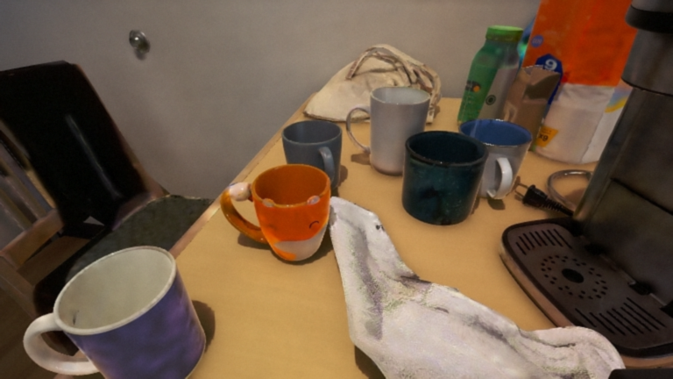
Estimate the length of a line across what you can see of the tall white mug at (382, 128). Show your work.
True size: about 12.6 cm
Opposite edges: (369, 155), (404, 86)
Size in pixels = sqrt((404 - 369)^2 + (155 - 86)^2) = 77 px
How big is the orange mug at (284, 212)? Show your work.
True size: about 12.0 cm
Opposite edges: (222, 212), (329, 212)
Size in pixels = 329 - 222 = 107 px
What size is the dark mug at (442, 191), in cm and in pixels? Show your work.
True size: about 13.3 cm
Opposite edges: (440, 225), (448, 131)
Size in pixels = sqrt((448 - 440)^2 + (225 - 131)^2) = 94 px
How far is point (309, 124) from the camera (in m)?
0.505
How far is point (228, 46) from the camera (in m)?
0.913
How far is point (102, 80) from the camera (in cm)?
106.7
